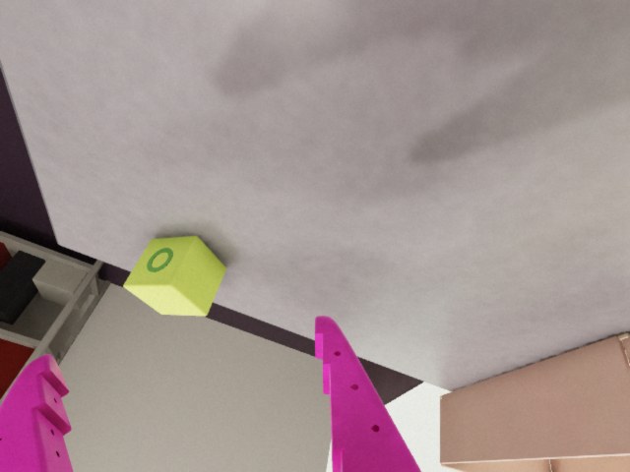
The green cube seen at (176, 287) is how far from the camera? No need to be exact.

Looks like 16cm.

What is the direct line distance between the green cube seen at (176, 287) and point (371, 144)? No need to be exact.

It's about 11cm.

What's the distance between point (415, 130) and point (153, 125)? No need to be exact.

About 9cm.

Tell me the distance from the viewpoint to point (474, 226). No need to be exact.

13cm.

Please compare point (415, 130) and point (6, 160) and say which is nearer to the camera.

Closer: point (415, 130)

Which of these is closer to the viewer: point (274, 36) or point (153, 125)?

Point (274, 36), by the look of it.

Point (192, 112) is how far from the camera? No need to be exact.

About 12cm.

